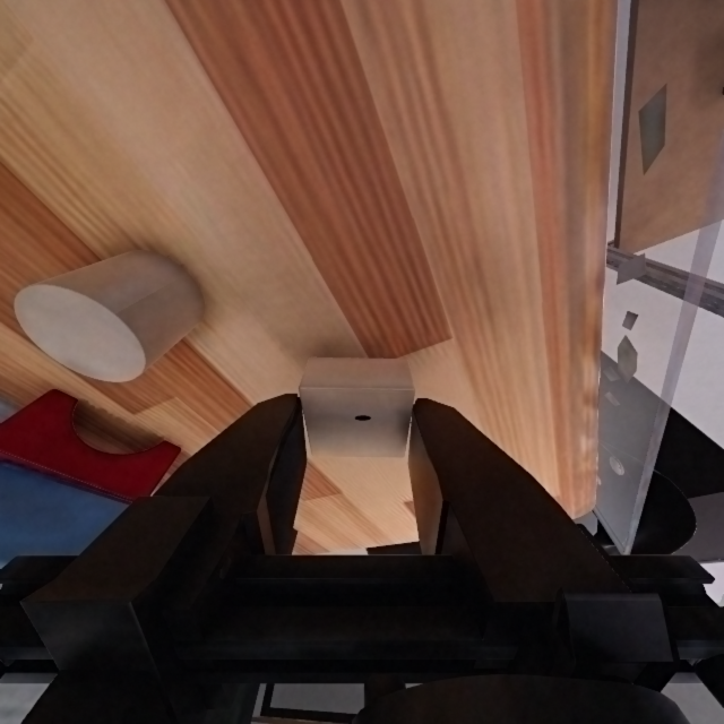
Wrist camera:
Work out how far the red arch block at (50,421) is from the camera's viewpoint. In metres, please. -> 0.110 m
Checking alignment with the red arch block at (50,421): does the arm go left or right? -> left
